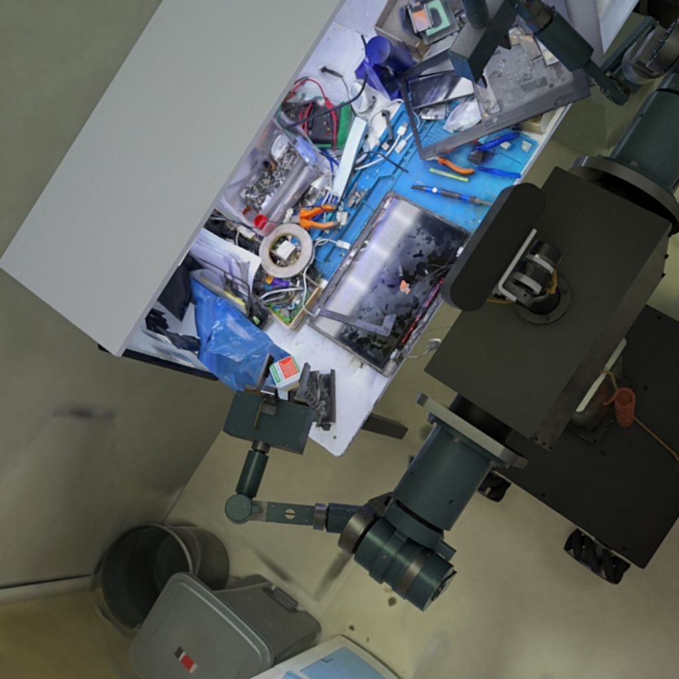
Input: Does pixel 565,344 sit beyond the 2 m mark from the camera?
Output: nope
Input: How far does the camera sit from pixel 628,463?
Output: 1.91 m
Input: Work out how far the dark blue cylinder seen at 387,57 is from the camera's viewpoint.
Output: 1.59 m
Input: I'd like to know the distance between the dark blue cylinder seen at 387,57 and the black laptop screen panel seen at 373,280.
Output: 0.45 m
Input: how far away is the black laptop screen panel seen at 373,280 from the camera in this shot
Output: 1.69 m
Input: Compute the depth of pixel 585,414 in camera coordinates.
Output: 1.51 m
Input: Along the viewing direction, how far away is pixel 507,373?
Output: 0.99 m
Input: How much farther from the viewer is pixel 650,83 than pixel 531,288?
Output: 1.32 m
